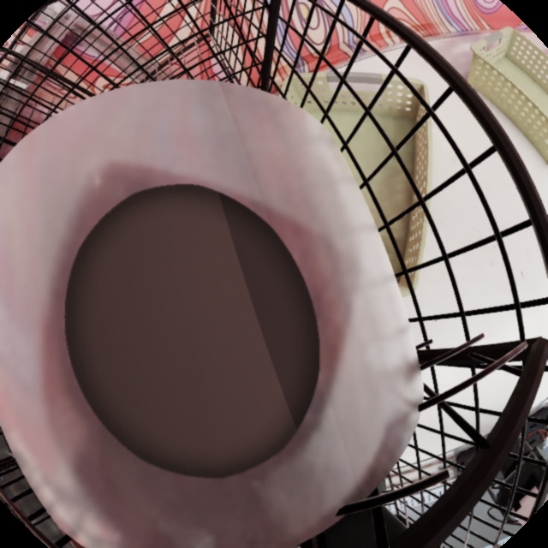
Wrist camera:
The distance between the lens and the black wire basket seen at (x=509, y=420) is 0.014 m.
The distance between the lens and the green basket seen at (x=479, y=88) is 0.228 m.
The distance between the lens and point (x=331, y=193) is 0.024 m.
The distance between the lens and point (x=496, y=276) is 0.247 m.
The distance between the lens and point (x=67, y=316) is 0.018 m.
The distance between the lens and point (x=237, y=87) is 0.021 m.
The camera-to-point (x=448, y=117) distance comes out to 0.269 m.
